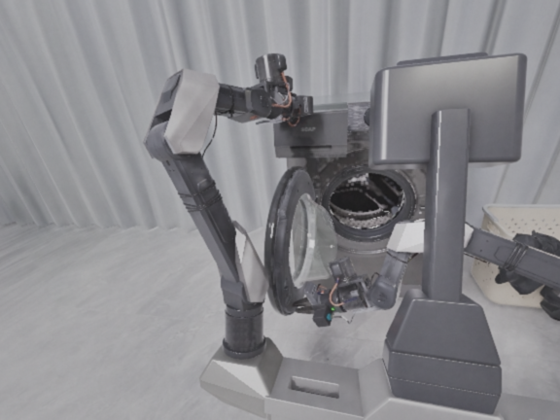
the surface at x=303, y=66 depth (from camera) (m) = 1.25
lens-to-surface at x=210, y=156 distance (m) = 1.57
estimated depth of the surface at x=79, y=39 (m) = 1.34
